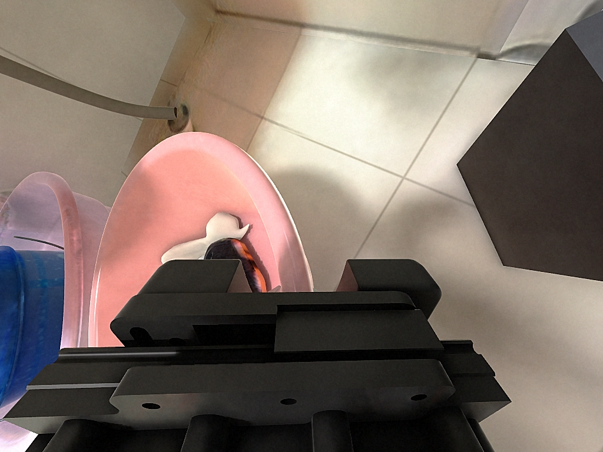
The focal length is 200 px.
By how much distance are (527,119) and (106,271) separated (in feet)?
1.45

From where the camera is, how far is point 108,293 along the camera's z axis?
9.95 inches

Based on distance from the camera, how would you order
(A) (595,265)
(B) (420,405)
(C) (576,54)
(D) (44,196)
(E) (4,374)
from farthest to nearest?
1. (D) (44,196)
2. (E) (4,374)
3. (A) (595,265)
4. (C) (576,54)
5. (B) (420,405)

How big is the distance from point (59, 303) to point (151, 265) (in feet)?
0.68

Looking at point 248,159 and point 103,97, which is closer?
point 248,159

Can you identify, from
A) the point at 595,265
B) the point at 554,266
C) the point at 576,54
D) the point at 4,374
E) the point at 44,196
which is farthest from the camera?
the point at 44,196

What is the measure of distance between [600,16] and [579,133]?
0.05 metres

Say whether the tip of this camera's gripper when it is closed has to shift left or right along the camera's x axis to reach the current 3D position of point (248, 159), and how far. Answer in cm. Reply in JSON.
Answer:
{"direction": "left", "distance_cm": 2.7}

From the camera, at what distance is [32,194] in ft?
1.46

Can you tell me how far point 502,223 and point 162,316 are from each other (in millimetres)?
303

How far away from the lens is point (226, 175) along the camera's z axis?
0.18 metres

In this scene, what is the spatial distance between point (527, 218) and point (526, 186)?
31 mm

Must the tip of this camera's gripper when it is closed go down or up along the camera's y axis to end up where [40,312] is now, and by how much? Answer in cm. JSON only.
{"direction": "down", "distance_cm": 8.2}

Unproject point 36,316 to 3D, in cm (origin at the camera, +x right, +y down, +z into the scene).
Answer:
(-40.1, 13.8, 30.4)

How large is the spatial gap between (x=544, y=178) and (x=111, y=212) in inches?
16.46

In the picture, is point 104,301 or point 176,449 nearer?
point 176,449

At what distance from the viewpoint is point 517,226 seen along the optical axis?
7.60 inches

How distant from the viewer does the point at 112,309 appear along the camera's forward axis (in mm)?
252

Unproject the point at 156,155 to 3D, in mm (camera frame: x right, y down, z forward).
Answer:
(-142, -69, 196)

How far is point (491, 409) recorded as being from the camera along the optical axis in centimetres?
3.5

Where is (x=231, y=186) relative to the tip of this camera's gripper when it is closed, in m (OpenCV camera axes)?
(-0.067, -0.092, 0.051)

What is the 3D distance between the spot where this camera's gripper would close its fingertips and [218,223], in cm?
15.7

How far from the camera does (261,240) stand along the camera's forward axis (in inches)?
10.50

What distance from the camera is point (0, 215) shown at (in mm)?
459

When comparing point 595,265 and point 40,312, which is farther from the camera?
point 40,312

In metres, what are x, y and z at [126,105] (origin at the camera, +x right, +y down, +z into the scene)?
(-0.437, -0.301, 0.500)

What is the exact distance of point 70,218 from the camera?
0.31 meters
